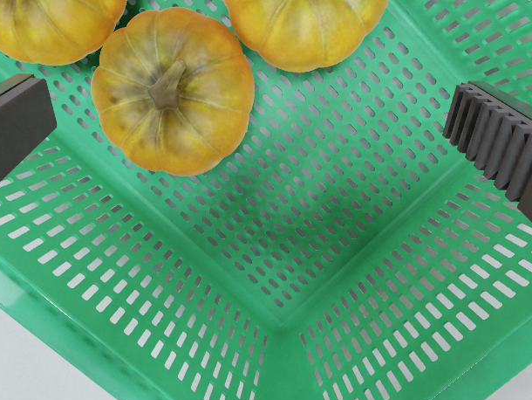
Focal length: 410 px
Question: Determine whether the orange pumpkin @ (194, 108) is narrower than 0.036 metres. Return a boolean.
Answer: False

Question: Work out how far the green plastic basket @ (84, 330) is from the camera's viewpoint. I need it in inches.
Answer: About 6.5 inches.

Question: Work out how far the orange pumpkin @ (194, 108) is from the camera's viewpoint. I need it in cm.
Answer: Around 18.7 centimetres.

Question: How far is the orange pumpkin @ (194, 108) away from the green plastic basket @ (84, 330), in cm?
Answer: I'd say 10.6 centimetres.

